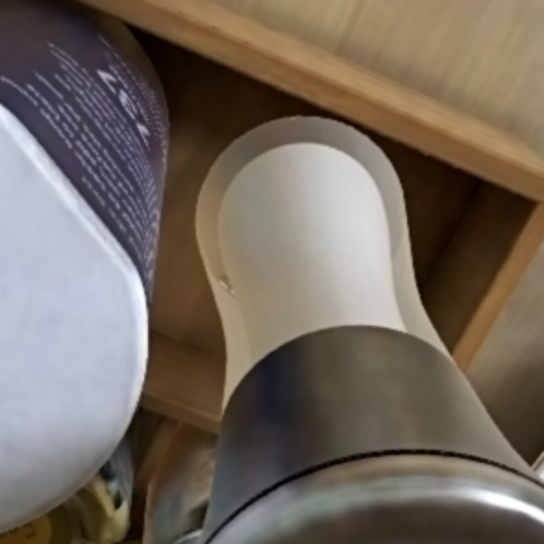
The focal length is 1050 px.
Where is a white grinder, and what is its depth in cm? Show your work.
Position in the image: (284, 200)
Edges: (207, 276), (408, 231)
Span in pixels = sqrt((408 - 207)**2 + (276 - 231)**2) = 206 px
Real span ~ 5.1 cm
Distance from the camera = focal length * real span / span in pixels = 1050 * 5.1 / 206 = 26.0 cm
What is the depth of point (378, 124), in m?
0.253
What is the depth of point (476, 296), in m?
0.277
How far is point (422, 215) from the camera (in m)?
0.307
